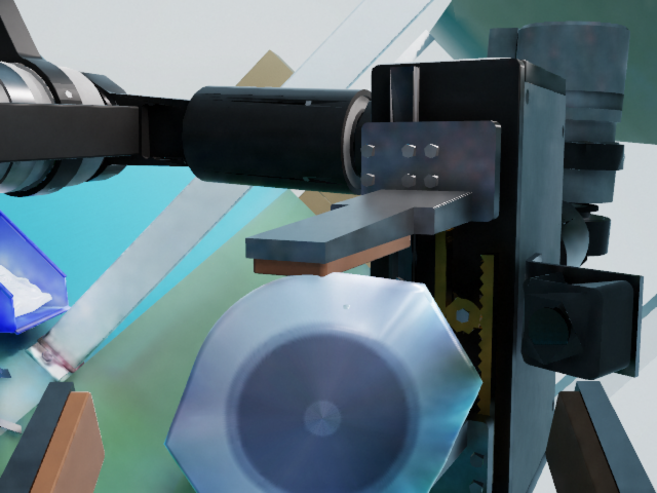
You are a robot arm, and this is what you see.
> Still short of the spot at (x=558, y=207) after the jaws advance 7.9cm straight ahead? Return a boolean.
True
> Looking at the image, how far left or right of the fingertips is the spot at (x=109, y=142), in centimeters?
Left by 14.0cm.
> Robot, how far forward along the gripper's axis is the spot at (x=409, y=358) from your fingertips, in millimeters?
12mm.
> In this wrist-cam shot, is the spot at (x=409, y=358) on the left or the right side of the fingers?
Right.
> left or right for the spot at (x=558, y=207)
Right.
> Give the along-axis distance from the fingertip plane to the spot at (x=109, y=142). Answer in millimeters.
358mm.
